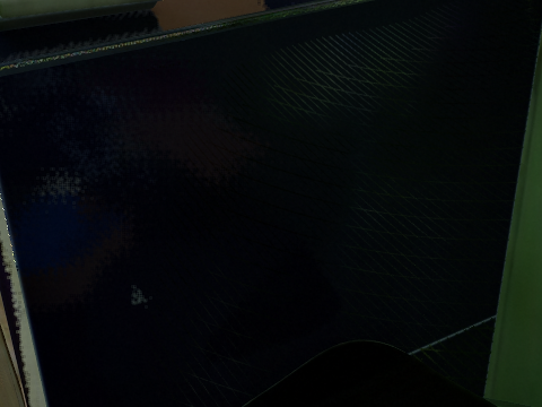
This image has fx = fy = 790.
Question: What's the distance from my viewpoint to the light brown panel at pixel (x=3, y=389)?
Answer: 96.6 centimetres

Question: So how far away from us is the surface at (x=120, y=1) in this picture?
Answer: 53.5 centimetres

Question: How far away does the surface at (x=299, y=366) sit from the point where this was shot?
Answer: 75.5 centimetres

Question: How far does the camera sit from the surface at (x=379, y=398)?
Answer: 70.8 centimetres

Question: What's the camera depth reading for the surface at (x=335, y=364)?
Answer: 74.7 centimetres

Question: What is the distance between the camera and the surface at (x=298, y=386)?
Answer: 72.3 centimetres

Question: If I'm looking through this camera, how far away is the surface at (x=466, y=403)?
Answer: 70.2 centimetres

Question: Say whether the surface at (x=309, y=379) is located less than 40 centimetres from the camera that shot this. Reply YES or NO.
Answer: NO

